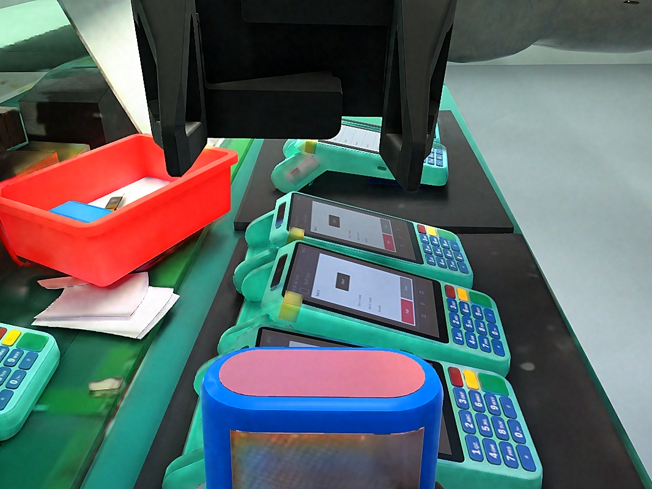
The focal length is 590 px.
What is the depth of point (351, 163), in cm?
57.1
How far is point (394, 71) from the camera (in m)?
0.20
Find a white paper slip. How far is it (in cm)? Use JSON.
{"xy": [151, 304], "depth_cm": 41.9}
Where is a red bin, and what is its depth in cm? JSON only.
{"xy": [59, 238], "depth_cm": 42.2}
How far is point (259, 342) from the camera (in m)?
0.30
